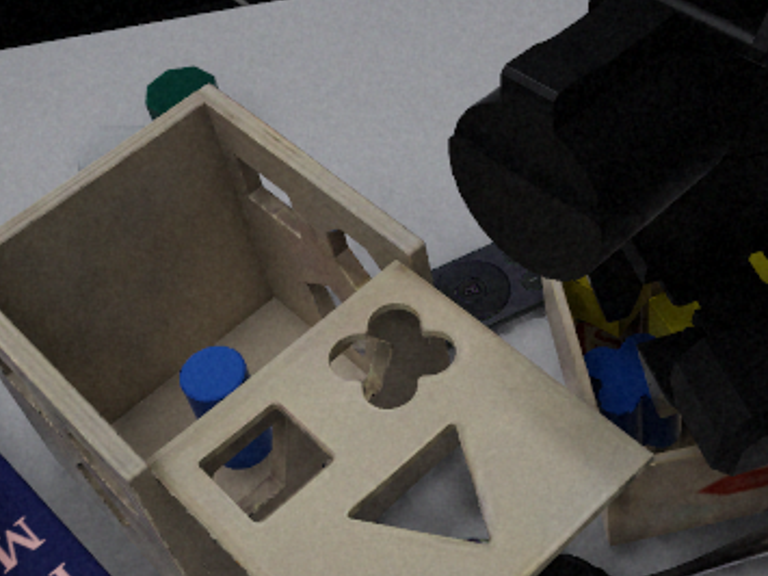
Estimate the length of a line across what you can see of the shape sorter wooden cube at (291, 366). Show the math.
Physical size: about 17.2 cm
Opposite edges: (123, 533), (421, 240)
Apparent size = sqrt((421 - 123)^2 + (533 - 240)^2) = 418 px
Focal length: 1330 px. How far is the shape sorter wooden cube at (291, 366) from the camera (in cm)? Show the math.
Distance from the camera = focal length * physical size / apparent size = 1330 * 17.2 / 418 = 54.7 cm
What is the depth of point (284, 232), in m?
0.594
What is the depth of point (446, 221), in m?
0.697
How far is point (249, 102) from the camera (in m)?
0.772
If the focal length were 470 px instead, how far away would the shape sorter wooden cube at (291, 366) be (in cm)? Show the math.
Distance from the camera = focal length * physical size / apparent size = 470 * 17.2 / 418 = 19.3 cm
